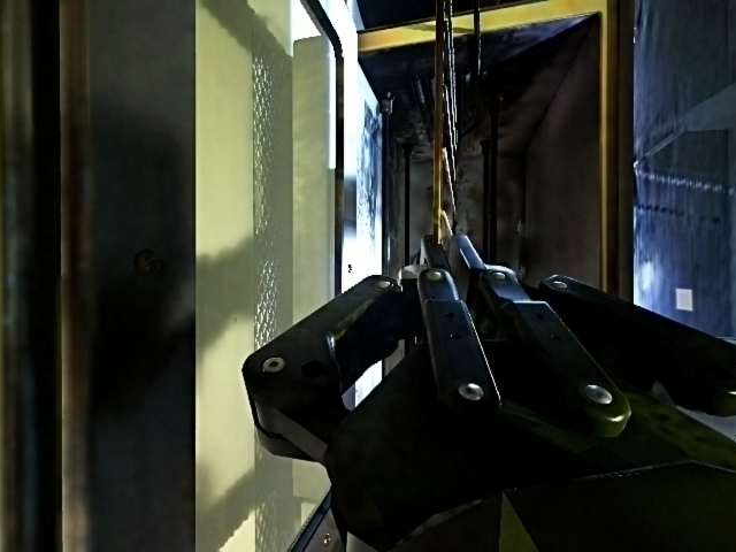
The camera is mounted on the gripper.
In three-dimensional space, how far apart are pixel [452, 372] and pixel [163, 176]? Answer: Straight line: 9.0 centimetres.
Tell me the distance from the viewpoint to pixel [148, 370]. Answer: Around 9.3 centimetres.
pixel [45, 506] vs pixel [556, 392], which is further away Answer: Pixel [45, 506].
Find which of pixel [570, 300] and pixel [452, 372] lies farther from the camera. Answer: Pixel [570, 300], I'd say.
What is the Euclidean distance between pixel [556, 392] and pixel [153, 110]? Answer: 12.0 centimetres
